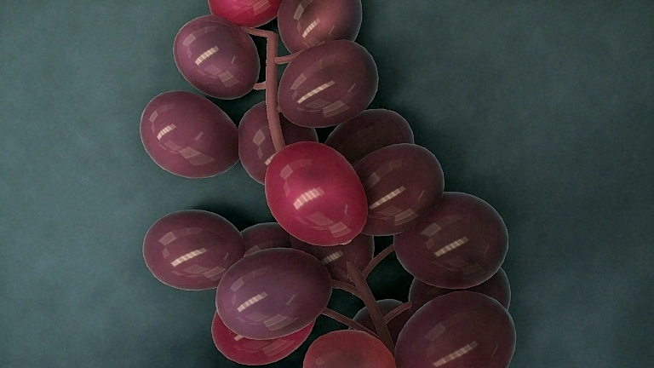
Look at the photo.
3D dist the spot at pixel (140, 58) to the red grapes seen at (215, 55) (millimeters)	28
depth to the red grapes seen at (215, 55) (millimeters)	147
camera-nearest of the spot at pixel (248, 209) and the spot at pixel (351, 226)	spot at pixel (351, 226)
nearer to lens (the spot at pixel (251, 278) / the spot at pixel (140, 58))	spot at pixel (251, 278)
distance from camera to the spot at pixel (423, 337) (millimeters)	126
